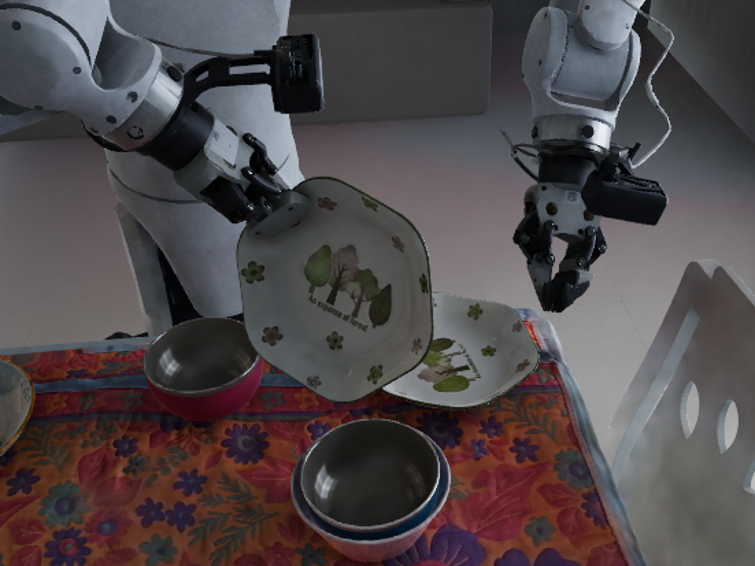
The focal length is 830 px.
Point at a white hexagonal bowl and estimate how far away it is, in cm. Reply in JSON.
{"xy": [341, 263], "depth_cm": 75.2}
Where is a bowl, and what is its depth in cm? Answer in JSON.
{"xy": [219, 367], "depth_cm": 93.5}
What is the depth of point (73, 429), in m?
0.873
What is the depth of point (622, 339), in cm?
217.8
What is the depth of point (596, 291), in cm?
234.3
